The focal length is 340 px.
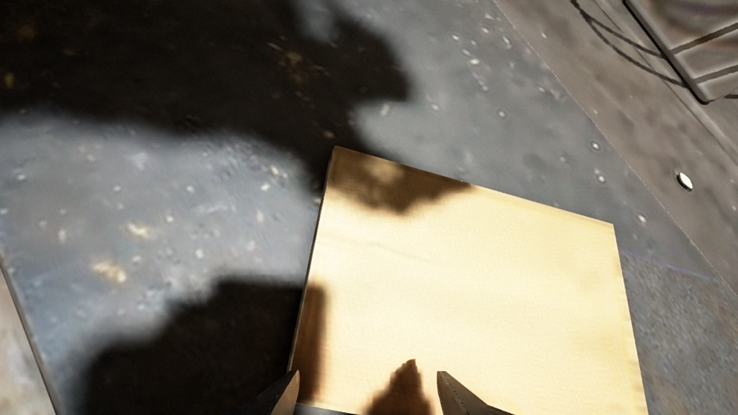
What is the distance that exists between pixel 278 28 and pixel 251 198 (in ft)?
0.376

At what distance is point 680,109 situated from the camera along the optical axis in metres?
0.353

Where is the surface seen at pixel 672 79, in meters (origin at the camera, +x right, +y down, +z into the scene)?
(0.328, -0.138, 0.372)

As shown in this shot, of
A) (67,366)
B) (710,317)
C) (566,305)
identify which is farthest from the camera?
(710,317)

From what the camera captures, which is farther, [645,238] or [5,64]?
[645,238]

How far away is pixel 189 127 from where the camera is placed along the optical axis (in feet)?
0.555

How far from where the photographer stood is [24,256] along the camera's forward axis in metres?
0.131

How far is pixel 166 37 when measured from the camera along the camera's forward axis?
0.608ft

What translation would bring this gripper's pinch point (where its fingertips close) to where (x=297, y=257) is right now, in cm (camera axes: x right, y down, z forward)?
(-3.3, -3.5, 4.2)

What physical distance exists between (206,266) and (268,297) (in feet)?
0.096

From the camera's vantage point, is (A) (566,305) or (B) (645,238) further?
(B) (645,238)

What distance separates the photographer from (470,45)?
25.8cm

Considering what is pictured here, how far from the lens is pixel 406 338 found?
0.143 meters

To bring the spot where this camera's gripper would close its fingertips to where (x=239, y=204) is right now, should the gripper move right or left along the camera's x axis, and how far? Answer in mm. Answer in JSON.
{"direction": "left", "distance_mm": 61}

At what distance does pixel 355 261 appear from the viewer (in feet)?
0.490

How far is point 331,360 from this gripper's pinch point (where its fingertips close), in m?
0.020

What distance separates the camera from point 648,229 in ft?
0.778

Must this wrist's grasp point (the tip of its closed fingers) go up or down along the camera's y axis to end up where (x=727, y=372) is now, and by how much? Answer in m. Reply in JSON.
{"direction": "down", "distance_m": 0.042}

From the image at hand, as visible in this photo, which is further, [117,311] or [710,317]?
[710,317]

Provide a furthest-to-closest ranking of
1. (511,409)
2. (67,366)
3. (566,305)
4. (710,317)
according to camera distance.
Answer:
(710,317), (566,305), (511,409), (67,366)

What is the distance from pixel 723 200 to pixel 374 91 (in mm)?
341

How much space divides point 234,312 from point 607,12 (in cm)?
48.4

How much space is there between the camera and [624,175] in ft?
0.827

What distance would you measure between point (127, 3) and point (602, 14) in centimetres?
44.9

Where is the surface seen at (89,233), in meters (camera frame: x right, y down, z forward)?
(-0.114, 0.011, 0.140)

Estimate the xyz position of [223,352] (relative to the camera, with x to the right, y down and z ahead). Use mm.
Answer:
(-58, 58, 137)

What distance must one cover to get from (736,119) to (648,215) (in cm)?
26.8
